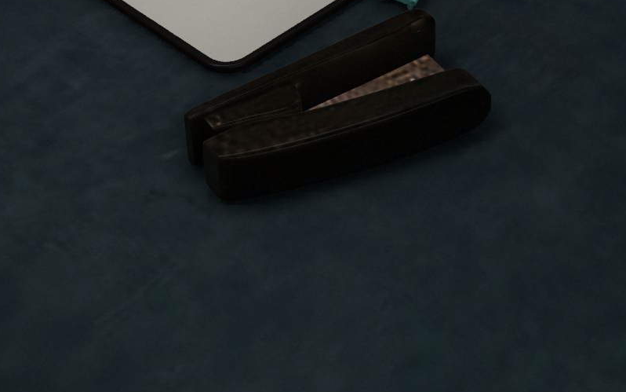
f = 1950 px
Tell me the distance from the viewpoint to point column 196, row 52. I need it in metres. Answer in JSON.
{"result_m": 0.835}

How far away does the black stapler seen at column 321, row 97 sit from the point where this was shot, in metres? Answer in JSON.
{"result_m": 0.800}

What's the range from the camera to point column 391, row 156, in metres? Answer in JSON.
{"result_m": 0.780}

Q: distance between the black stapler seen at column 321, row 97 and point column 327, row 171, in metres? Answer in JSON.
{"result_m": 0.042}

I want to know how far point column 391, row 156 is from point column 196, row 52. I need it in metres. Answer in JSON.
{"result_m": 0.108}

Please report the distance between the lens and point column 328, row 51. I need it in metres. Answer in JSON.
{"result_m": 0.794}

